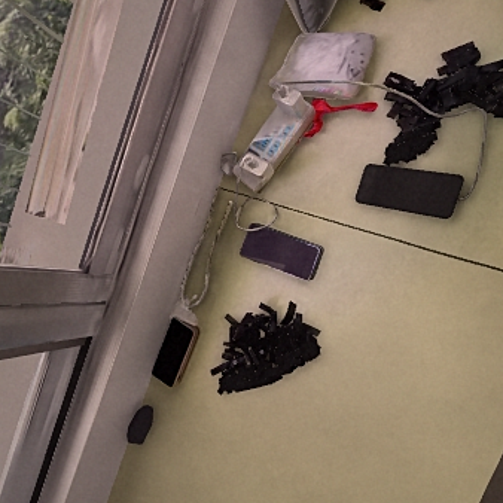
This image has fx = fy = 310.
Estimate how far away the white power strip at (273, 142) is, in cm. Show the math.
True size ≈ 8.2 cm
Opposite edges: (258, 131), (290, 154)
Size in the image = √((290 - 258)² + (154 - 131)²) = 39 px
Depth = focal length × true size / size in the image = 310 × 8.2 / 39 = 65.2 cm
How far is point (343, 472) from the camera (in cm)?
54.0
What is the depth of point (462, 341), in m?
0.478
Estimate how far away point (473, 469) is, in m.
0.458
